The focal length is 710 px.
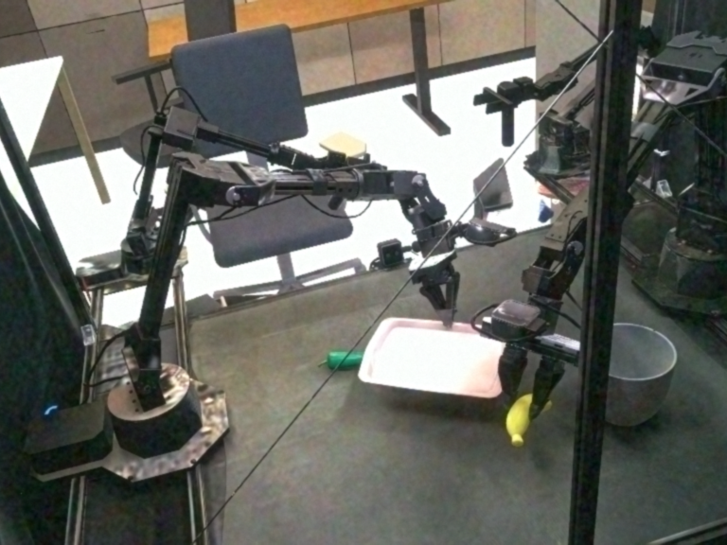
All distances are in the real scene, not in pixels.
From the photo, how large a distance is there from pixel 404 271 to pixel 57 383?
694 mm

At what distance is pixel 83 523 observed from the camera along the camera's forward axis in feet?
3.236

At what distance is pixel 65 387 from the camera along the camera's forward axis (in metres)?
1.332

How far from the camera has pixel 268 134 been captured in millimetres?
2611

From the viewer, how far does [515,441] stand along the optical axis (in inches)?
36.80

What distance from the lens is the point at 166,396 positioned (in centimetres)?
104.5

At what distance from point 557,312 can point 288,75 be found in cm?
185.6

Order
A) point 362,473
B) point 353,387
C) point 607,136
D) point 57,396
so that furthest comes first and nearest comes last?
point 57,396 → point 353,387 → point 362,473 → point 607,136

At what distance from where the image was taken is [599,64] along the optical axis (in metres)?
0.503

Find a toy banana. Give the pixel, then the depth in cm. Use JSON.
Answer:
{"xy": [520, 421], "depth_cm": 94.7}

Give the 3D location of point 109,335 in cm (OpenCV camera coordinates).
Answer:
(-49.2, 12.2, 136.7)

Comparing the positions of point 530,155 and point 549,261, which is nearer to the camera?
point 549,261

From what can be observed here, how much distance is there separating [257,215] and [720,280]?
1573 millimetres

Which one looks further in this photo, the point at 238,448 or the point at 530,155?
the point at 530,155

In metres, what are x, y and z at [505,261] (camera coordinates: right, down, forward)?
(0.282, -0.021, 1.411)

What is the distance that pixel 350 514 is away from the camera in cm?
95.3

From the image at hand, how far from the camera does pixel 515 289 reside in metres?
1.331

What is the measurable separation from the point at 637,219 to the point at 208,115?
1587mm
